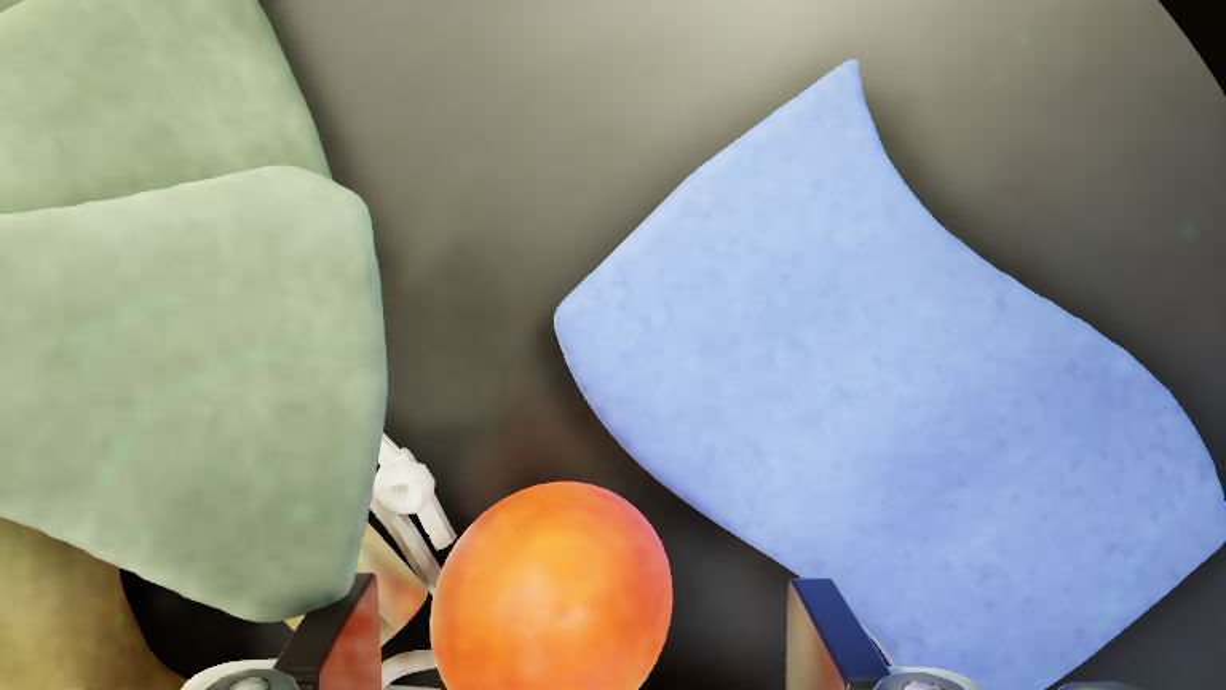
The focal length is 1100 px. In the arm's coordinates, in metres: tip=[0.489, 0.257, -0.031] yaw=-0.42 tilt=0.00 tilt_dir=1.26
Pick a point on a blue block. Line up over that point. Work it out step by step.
Blue block: pixel (901, 454)
Going straight down, the gripper lands at: (589, 547)
Error right in the picture ~ 0.057 m
Error up in the picture ~ 0.023 m
Picture right, in the arm's axes = (cos(yaw), sin(yaw)) = (cos(-0.42), sin(-0.42)) = (0.913, -0.408)
Picture up, in the arm's axes = (-sin(yaw), cos(yaw)) = (0.408, 0.913)
Move = error right * picture right + error up * picture up = 0.057 * (0.913, -0.408) + 0.023 * (0.408, 0.913) = (0.061, -0.002) m
New position = tip + move = (0.489, 0.257) + (0.061, -0.002) = (0.550, 0.255) m
Distance to move = sqrt(0.061**2 + (-0.002)**2) = 0.061 m
Lined up already (within 0.02 m)? 0.061 >= 0.02, so no
